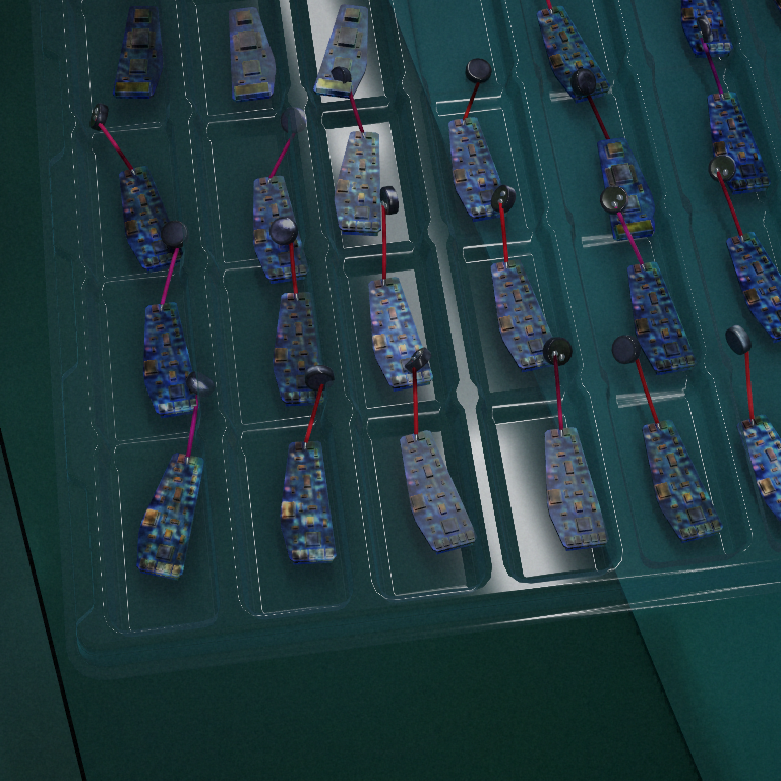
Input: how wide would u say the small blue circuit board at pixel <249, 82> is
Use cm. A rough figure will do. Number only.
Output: 1
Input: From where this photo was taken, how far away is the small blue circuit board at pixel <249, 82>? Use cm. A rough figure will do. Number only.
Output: 44
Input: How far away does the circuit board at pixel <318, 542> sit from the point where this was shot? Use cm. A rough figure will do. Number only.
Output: 38
